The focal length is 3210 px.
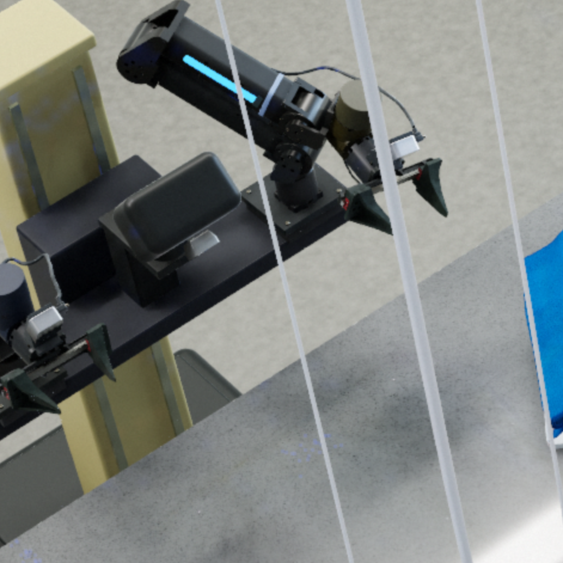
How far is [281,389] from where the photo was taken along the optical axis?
468.9 cm

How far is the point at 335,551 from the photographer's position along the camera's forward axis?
4447 mm

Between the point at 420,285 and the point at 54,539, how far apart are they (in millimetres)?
683

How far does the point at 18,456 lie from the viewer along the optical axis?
5464 mm

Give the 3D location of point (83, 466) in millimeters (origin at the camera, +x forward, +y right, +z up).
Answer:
(5210, -321, -300)

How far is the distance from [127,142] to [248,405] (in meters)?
1.775

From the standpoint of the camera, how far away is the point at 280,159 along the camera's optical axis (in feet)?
15.250

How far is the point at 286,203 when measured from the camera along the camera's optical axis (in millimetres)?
4725

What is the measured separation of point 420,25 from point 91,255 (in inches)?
75.99

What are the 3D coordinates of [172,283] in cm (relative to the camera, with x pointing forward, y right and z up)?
(469.0, -15.9, -0.3)

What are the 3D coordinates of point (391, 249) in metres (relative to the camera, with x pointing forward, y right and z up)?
(6.025, 0.207, 0.061)

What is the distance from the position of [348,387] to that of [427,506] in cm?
26.9

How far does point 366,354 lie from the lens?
470.9cm

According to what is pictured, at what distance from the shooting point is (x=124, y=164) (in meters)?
4.766

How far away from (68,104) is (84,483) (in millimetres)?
840

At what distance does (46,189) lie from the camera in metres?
4.719

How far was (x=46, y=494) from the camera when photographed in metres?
5.365
